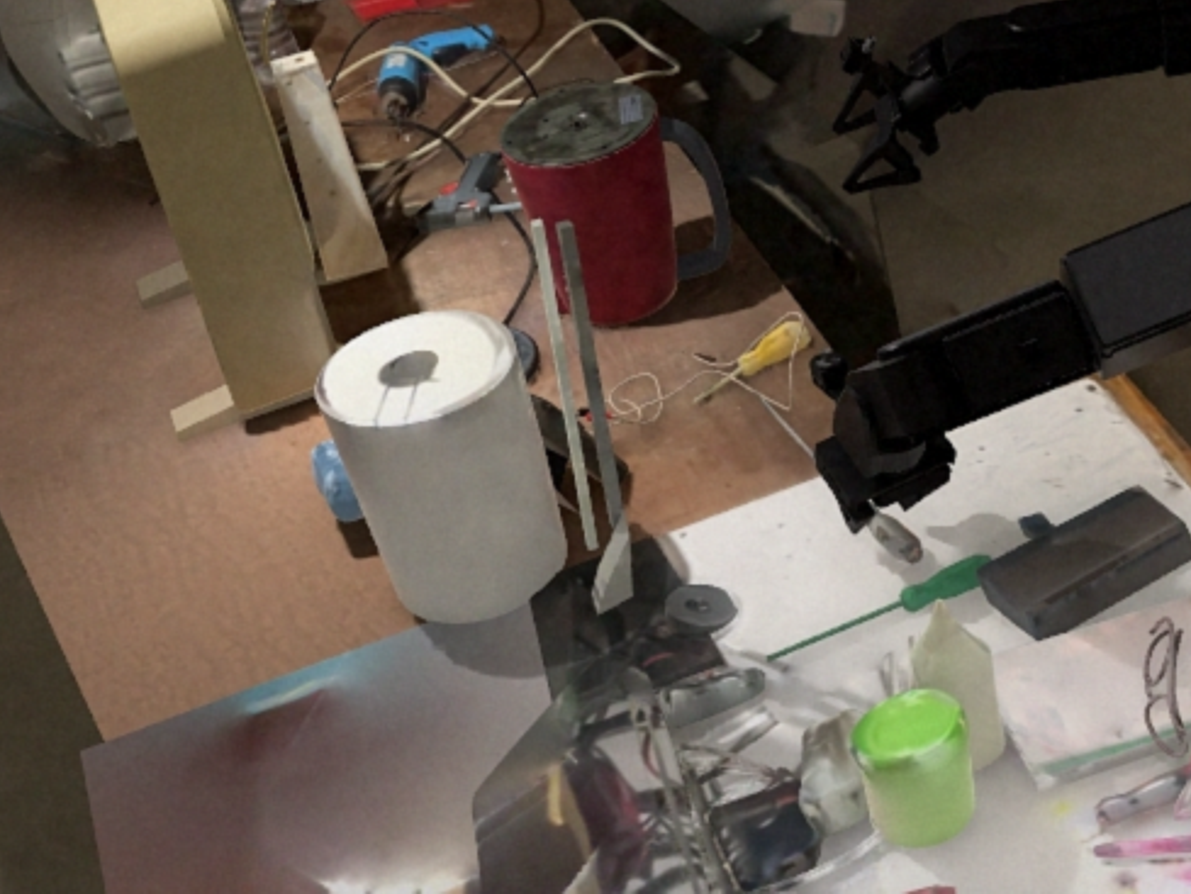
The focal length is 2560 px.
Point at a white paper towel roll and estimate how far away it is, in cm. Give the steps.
Pixel: (437, 432)
Endpoints: (394, 320), (513, 609)
Span in the image = sqrt((513 - 394)**2 + (609 - 320)**2) = 313 px
True span ~ 27.2 cm
Depth = focal length * true span / span in the image = 2560 * 27.2 / 313 = 222.5 cm
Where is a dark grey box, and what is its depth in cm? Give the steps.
Pixel: (1075, 583)
Endpoints: (991, 605), (1163, 506)
Span in the image = sqrt((1163 - 991)**2 + (605 - 506)**2) = 198 px
True span ~ 17.0 cm
Depth = focal length * true span / span in the image = 2560 * 17.0 / 198 = 219.8 cm
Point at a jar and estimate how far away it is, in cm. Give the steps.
Pixel: (899, 763)
Endpoints: (897, 694), (941, 842)
Span in the image = sqrt((941 - 897)**2 + (842 - 694)**2) = 154 px
True span ~ 11.3 cm
Depth = focal length * true span / span in the image = 2560 * 11.3 / 154 = 187.8 cm
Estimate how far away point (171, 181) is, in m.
2.368
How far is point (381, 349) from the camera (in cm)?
220.6
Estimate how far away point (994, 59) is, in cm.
258.9
